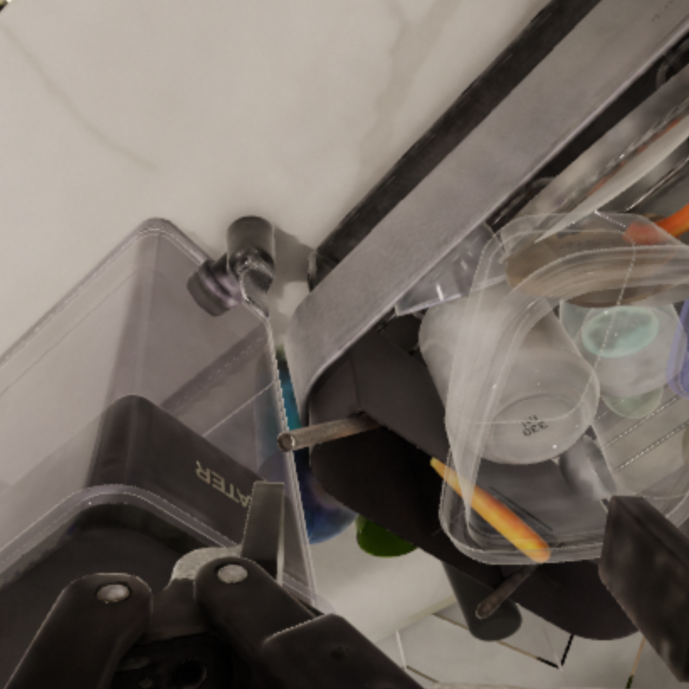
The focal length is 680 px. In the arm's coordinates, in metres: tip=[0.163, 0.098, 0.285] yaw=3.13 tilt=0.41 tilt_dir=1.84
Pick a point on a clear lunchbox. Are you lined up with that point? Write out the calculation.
Clear lunchbox: pixel (678, 422)
Going straight down, the gripper lands at: (305, 122)
Offset right in the image ≈ 0.141 m
Offset up in the image ≈ -0.062 m
Image right, in the arm's axes = (cos(yaw), sin(yaw)) = (cos(3.13), sin(3.13)) = (-1.000, 0.012)
Image up, in the arm's axes = (-sin(yaw), cos(yaw)) = (-0.012, -1.000)
Move = offset right · image right + offset up · image up = 0.141 · (-1.000, 0.012) + (-0.062) · (-0.012, -1.000) = (-0.140, 0.064) m
Target = tip + move = (0.163, 0.098) + (-0.140, 0.064) = (0.023, 0.162) m
Distance to move = √((-0.140)² + 0.064²) = 0.154 m
Lined up (within 0.02 m)? 0.154 ≥ 0.02, so no
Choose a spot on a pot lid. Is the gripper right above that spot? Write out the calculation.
Pot lid: pixel (602, 162)
Going straight down, the gripper lands at: (305, 122)
Offset right in the image ≈ 0.097 m
Offset up in the image ≈ 0.035 m (measured in the arm's xy plane; from this camera angle, the point appears below the landing spot)
Image right, in the arm's axes = (cos(yaw), sin(yaw)) = (cos(3.13), sin(3.13)) = (-1.000, 0.012)
Image up, in the arm's axes = (-sin(yaw), cos(yaw)) = (-0.012, -1.000)
Move = offset right · image right + offset up · image up = 0.097 · (-1.000, 0.012) + 0.035 · (-0.012, -1.000) = (-0.097, -0.034) m
Target = tip + move = (0.163, 0.098) + (-0.097, -0.034) = (0.066, 0.064) m
Distance to move = √((-0.097)² + (-0.034)²) = 0.103 m
Lined up (within 0.02 m)? 0.103 ≥ 0.02, so no
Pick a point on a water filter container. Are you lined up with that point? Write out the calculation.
Water filter container: pixel (185, 432)
Going straight down, the gripper lands at: (305, 122)
Offset right in the image ≈ -0.068 m
Offset up in the image ≈ -0.069 m
Image right, in the arm's axes = (cos(yaw), sin(yaw)) = (cos(3.13), sin(3.13)) = (-1.000, 0.012)
Image up, in the arm's axes = (-sin(yaw), cos(yaw)) = (-0.012, -1.000)
Move = offset right · image right + offset up · image up = -0.068 · (-1.000, 0.012) + (-0.069) · (-0.012, -1.000) = (0.069, 0.068) m
Target = tip + move = (0.163, 0.098) + (0.069, 0.068) = (0.232, 0.166) m
Distance to move = √(0.069² + 0.068²) = 0.097 m
Lined up (within 0.02 m)? 0.097 ≥ 0.02, so no
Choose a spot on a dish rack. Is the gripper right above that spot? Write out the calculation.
Dish rack: pixel (325, 363)
Going straight down, the gripper lands at: (305, 122)
Offset right in the image ≈ -0.001 m
Offset up in the image ≈ -0.080 m
Image right, in the arm's axes = (cos(yaw), sin(yaw)) = (cos(3.13), sin(3.13)) = (-1.000, 0.012)
Image up, in the arm's axes = (-sin(yaw), cos(yaw)) = (-0.012, -1.000)
Move = offset right · image right + offset up · image up = -0.001 · (-1.000, 0.012) + (-0.080) · (-0.012, -1.000) = (0.002, 0.080) m
Target = tip + move = (0.163, 0.098) + (0.002, 0.080) = (0.165, 0.178) m
Distance to move = √(0.002² + 0.080²) = 0.080 m
Lined up (within 0.02 m)? 0.080 ≥ 0.02, so no
